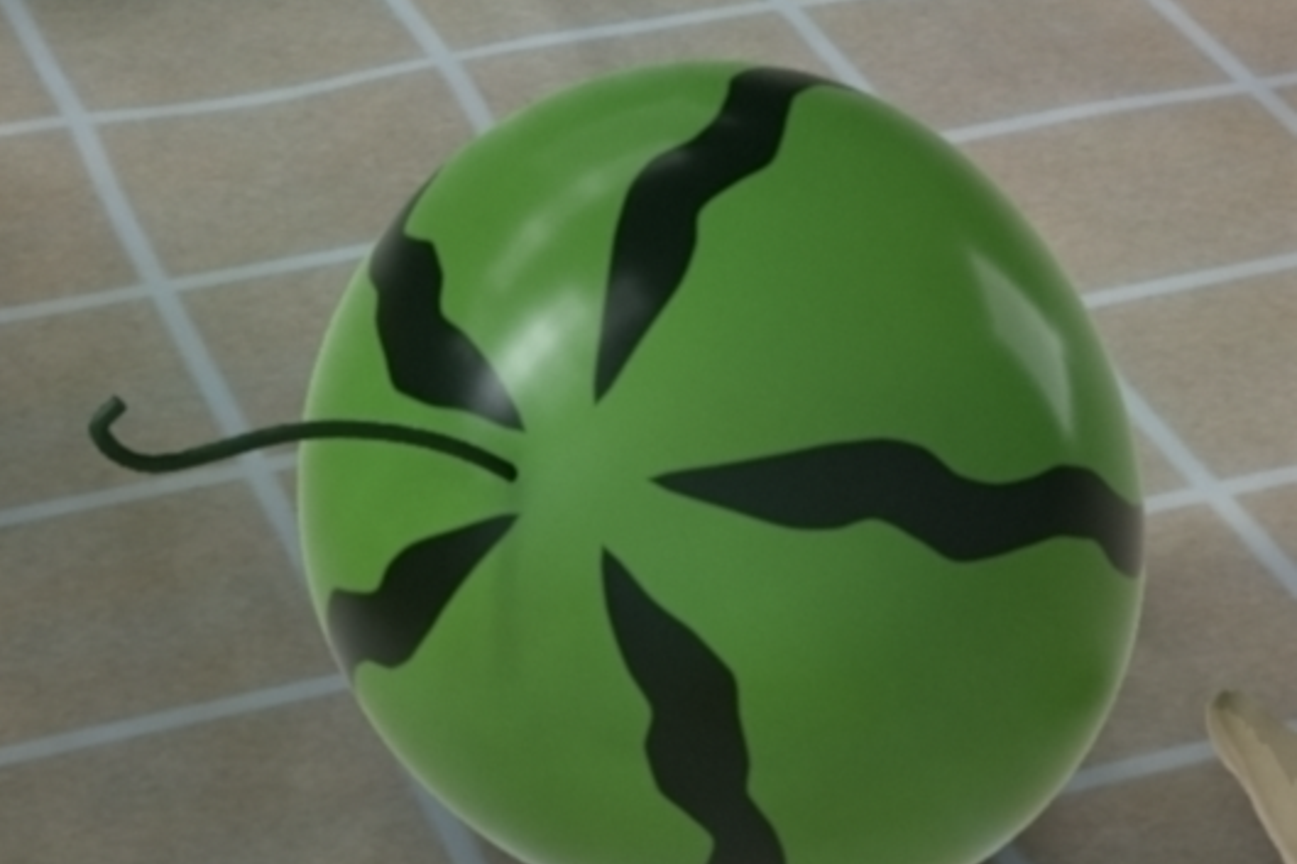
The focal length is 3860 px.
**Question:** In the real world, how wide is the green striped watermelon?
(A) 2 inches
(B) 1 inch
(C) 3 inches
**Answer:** C

